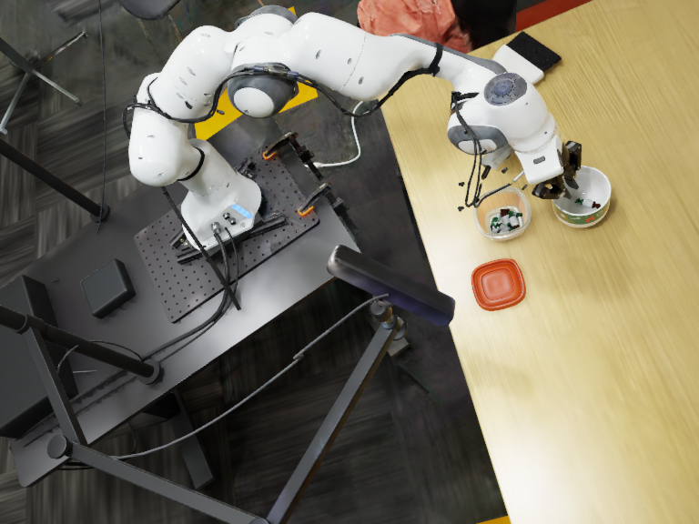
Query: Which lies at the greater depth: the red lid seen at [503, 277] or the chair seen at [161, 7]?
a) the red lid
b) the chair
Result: b
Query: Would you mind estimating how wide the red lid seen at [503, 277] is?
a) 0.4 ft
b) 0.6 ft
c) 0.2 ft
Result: a
